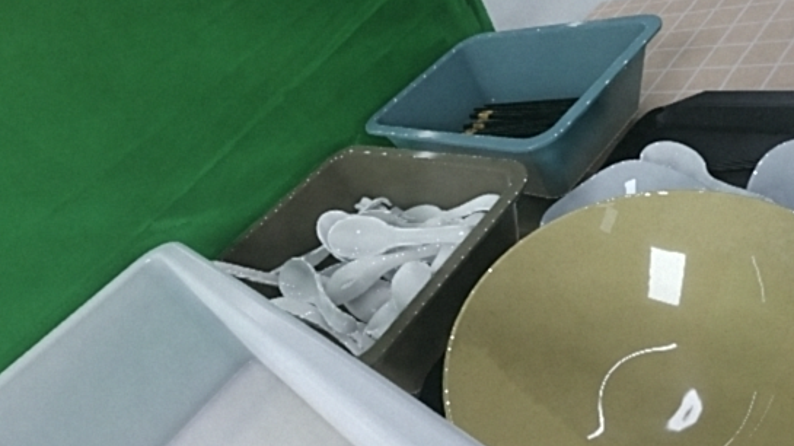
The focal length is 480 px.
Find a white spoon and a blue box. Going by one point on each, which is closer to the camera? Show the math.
White spoon: at (373, 239), depth ≈ 45.4 cm
Blue box: at (554, 63), depth ≈ 58.4 cm
Compare the depths: 45.4 < 58.4
Answer: white spoon
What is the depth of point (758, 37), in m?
0.537
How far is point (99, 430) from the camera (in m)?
0.425
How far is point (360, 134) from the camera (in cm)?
60.7
